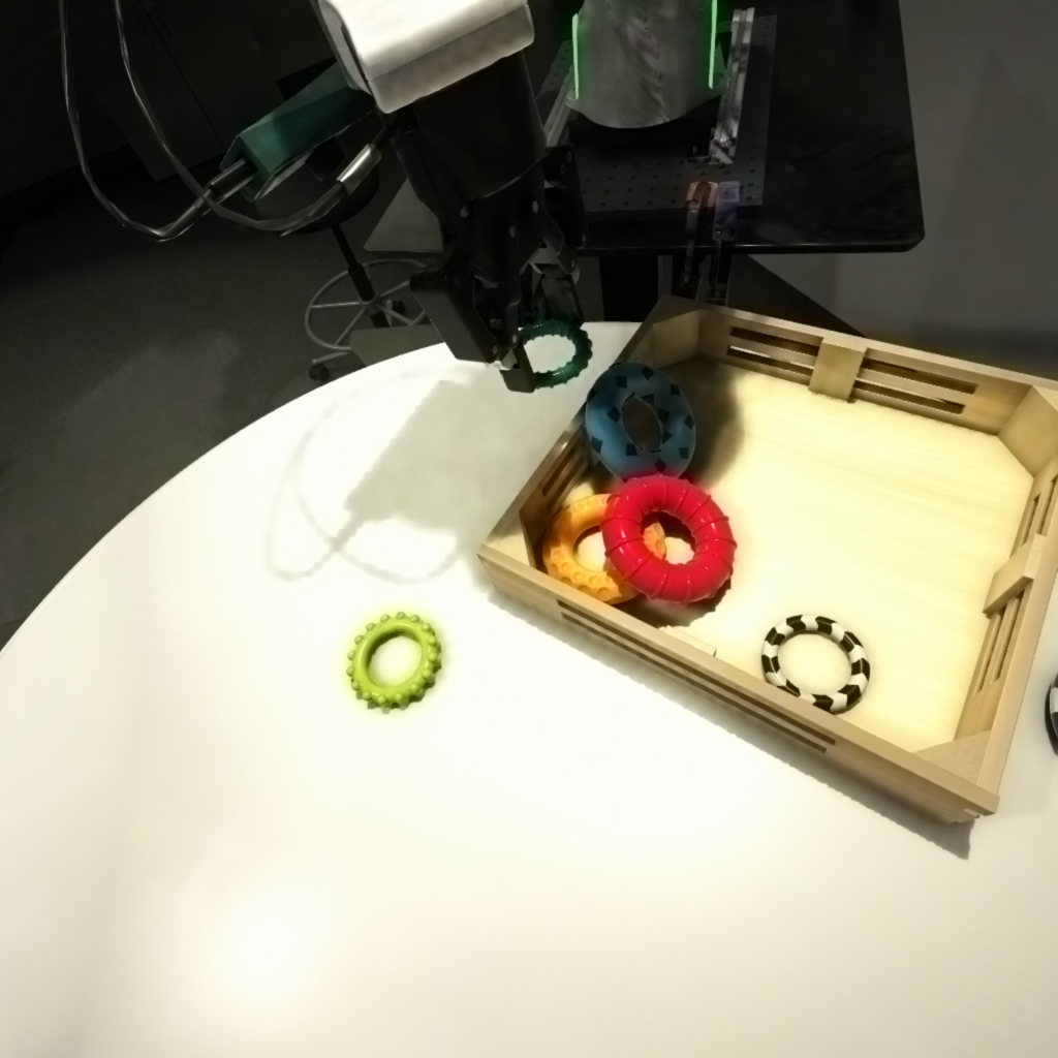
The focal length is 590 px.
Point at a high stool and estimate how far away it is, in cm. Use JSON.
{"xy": [327, 221], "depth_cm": 156.3}
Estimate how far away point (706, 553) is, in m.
0.384
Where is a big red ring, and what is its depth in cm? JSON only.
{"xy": [623, 503], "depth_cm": 38.4}
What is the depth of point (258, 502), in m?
0.529
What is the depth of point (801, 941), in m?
0.296
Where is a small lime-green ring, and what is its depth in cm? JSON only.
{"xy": [369, 692], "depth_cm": 39.7}
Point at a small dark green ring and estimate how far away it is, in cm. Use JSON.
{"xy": [543, 380], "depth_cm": 38.4}
